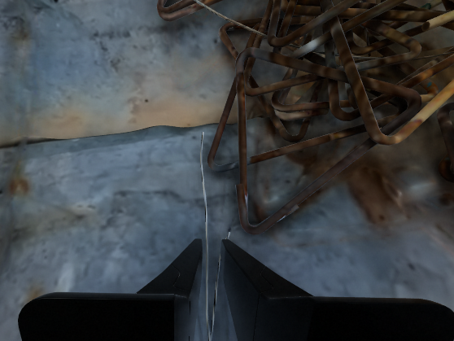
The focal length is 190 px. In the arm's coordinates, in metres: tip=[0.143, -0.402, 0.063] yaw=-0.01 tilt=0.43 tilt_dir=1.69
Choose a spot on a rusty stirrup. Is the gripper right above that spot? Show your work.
Rusty stirrup: pixel (400, 39)
Where the gripper would land: (210, 243)
Error right in the image ≈ 0.124 m
Error up in the image ≈ 0.137 m
Image right, in the arm's axes = (cos(yaw), sin(yaw)) = (cos(-0.01), sin(-0.01)) = (1.000, -0.010)
Image up, in the arm's axes = (-sin(yaw), cos(yaw)) = (0.010, 1.000)
Move = error right * image right + error up * image up = 0.124 * (1.000, -0.010) + 0.137 * (0.010, 1.000) = (0.125, 0.136) m
Goal = tip + move = (0.143, -0.402) + (0.125, 0.136) = (0.268, -0.266) m
Length of the move = sqrt(0.125^2 + 0.136^2) = 0.185 m
Lined up (within 0.02 m)? 0.185 >= 0.02, so no
